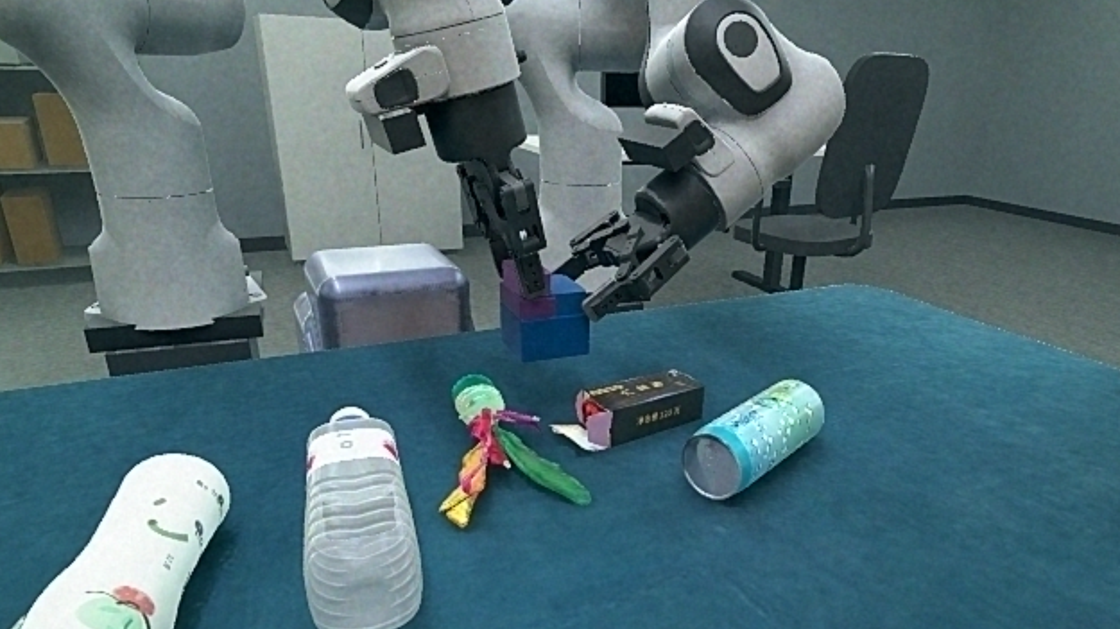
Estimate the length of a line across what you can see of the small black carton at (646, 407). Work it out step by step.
Physical span ≈ 14.4 cm
Edge pixels: (552, 428), (703, 395)
Span in pixels = sqrt((703 - 552)^2 + (428 - 395)^2) = 155 px
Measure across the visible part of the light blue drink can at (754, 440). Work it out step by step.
Physical span ≈ 5.6 cm
Edge pixels: (733, 408), (772, 467)
Span in pixels = sqrt((772 - 733)^2 + (467 - 408)^2) = 71 px
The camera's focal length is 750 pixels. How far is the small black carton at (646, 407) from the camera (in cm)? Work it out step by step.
Distance from the camera = focal length * physical span / span in pixels = 750 * 14.4 / 155 = 69.7 cm
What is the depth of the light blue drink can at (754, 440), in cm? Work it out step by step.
Distance from the camera = focal length * physical span / span in pixels = 750 * 5.6 / 71 = 59.2 cm
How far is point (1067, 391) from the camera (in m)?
0.81
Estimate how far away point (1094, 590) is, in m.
0.49
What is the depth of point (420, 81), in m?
0.54
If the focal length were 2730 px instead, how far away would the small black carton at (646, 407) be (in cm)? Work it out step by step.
Distance from the camera = focal length * physical span / span in pixels = 2730 * 14.4 / 155 = 253.6 cm
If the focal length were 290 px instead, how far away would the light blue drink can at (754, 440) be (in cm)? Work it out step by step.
Distance from the camera = focal length * physical span / span in pixels = 290 * 5.6 / 71 = 22.9 cm
